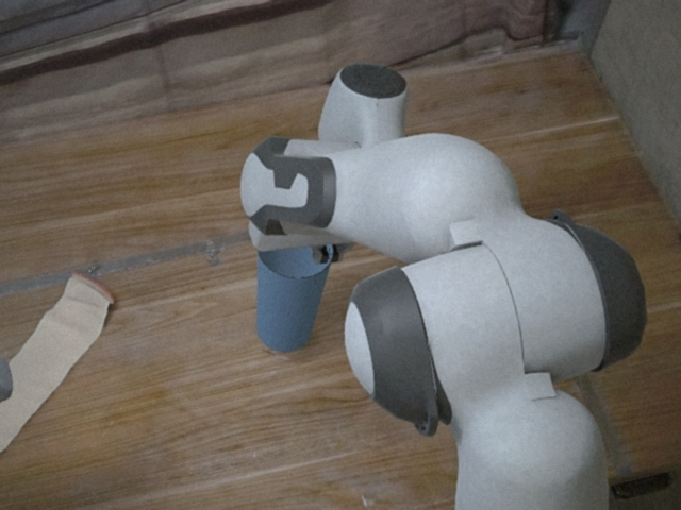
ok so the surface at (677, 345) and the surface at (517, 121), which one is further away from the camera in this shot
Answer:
surface at (517, 121)
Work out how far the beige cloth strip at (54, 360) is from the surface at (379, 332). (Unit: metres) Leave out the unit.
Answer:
0.86
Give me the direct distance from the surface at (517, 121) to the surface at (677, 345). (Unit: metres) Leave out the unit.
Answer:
0.44
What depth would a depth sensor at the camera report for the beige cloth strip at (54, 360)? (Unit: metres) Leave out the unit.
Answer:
1.59
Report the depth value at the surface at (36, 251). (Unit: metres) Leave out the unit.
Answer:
1.71
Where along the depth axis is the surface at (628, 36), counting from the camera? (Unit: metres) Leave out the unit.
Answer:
1.80
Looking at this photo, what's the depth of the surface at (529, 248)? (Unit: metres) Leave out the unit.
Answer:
0.87
